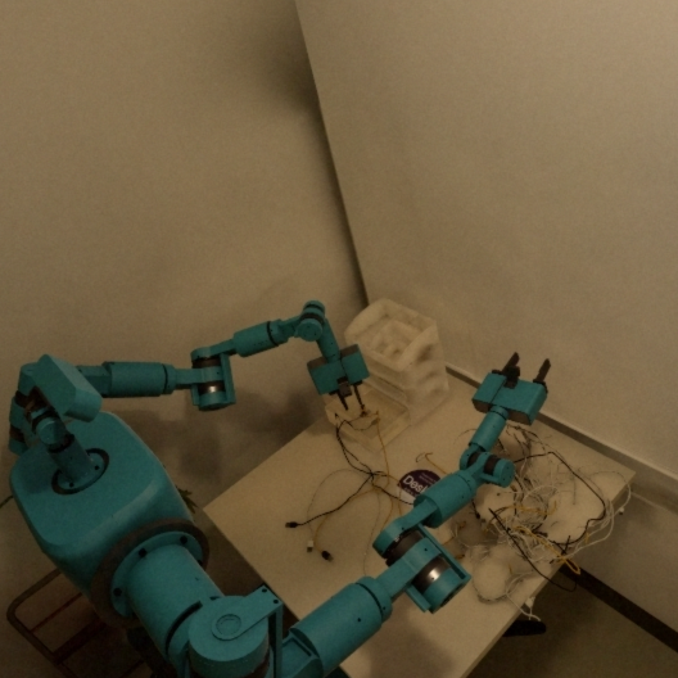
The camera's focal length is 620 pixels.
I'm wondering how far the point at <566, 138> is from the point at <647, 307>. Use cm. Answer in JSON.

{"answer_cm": 38}

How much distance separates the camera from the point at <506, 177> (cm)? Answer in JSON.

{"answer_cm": 132}

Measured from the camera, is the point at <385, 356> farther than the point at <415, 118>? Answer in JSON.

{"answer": true}

